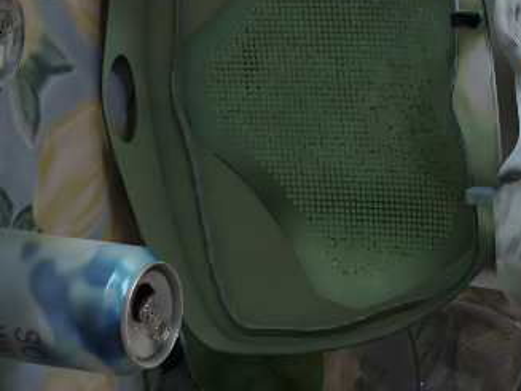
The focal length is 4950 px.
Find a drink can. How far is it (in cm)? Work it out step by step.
Position in the image: (82, 308)
Endpoints: (79, 369), (95, 241)
Apparent size = √((95 − 79)² + (369 − 241)²) = 129 px
True size ≈ 6.5 cm
Distance = focal length × true size / apparent size = 4950 × 6.5 / 129 = 249.4 cm
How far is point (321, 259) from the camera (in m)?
2.646
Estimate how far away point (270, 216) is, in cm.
265.2
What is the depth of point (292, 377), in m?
2.754
